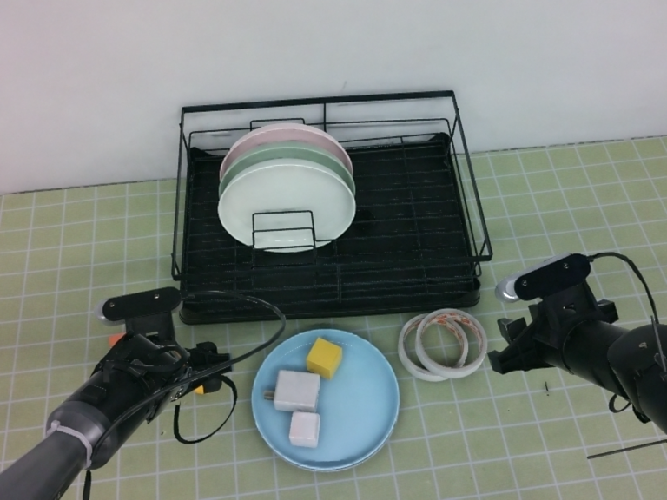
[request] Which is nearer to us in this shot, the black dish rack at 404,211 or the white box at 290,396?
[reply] The white box, by the look of it.
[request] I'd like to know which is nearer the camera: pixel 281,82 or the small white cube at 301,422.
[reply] The closer one is the small white cube at 301,422.
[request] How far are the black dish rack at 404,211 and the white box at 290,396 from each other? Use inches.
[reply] That's roughly 13.5 inches.
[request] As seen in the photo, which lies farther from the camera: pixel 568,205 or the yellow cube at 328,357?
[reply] Looks like pixel 568,205.
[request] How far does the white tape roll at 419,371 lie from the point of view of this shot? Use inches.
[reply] Around 36.4 inches.
